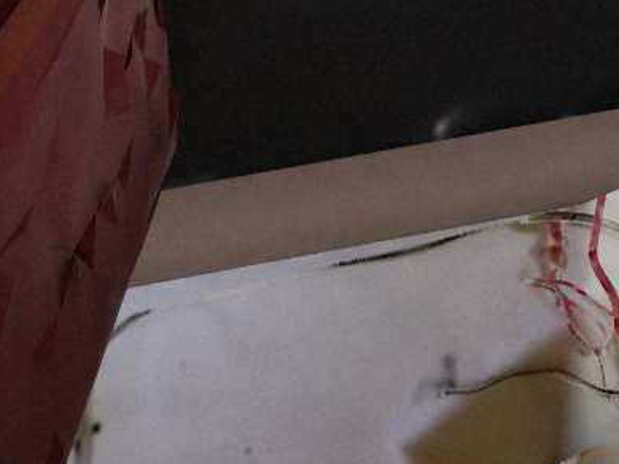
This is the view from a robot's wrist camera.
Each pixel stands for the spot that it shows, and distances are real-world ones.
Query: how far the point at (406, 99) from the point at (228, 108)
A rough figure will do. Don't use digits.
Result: Two centimetres
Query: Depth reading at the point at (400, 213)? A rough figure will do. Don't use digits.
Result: Twenty-five centimetres
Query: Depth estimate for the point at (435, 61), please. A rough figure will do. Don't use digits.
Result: Fourteen centimetres
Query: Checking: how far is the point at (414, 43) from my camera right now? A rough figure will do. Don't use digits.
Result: Fourteen centimetres
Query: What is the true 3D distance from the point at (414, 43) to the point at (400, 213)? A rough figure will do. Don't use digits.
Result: Twelve centimetres
